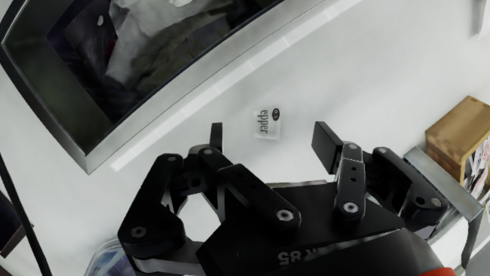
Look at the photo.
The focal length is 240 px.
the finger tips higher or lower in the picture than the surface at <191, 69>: lower
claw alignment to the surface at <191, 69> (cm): left: 5.6, up: 4.1
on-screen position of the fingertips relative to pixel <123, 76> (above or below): below
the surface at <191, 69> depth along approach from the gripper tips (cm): 2.2
